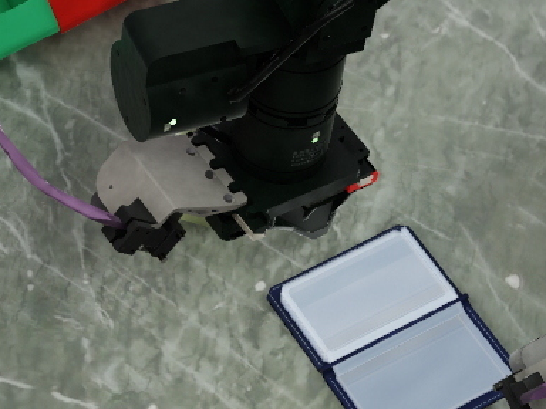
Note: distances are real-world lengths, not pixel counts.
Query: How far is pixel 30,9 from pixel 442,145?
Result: 0.29 meters.
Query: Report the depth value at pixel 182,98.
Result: 1.24 meters.
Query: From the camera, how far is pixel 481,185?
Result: 1.52 meters.
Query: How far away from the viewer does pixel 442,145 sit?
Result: 1.54 meters.
